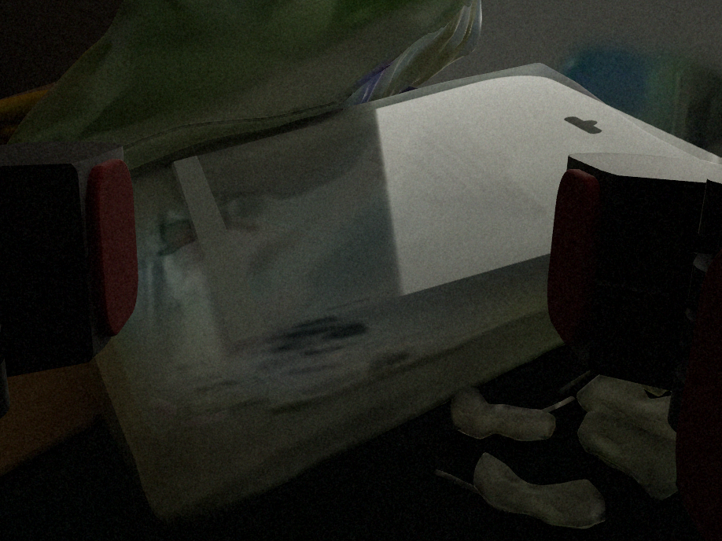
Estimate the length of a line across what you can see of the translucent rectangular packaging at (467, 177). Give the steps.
Real size ≈ 19.0 cm
Opposite edges: (199, 254), (651, 125)
Size in the image = √((651 − 199)² + (254 − 125)²) = 470 px
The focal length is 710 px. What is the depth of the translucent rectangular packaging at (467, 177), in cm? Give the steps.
Depth = focal length × real size / size in the image = 710 × 19.0 / 470 = 28.7 cm
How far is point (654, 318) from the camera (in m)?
0.128
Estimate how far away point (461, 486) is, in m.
0.204
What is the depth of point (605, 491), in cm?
19.4
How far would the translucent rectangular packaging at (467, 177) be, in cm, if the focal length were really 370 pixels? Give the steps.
Depth = focal length × real size / size in the image = 370 × 19.0 / 470 = 15.0 cm
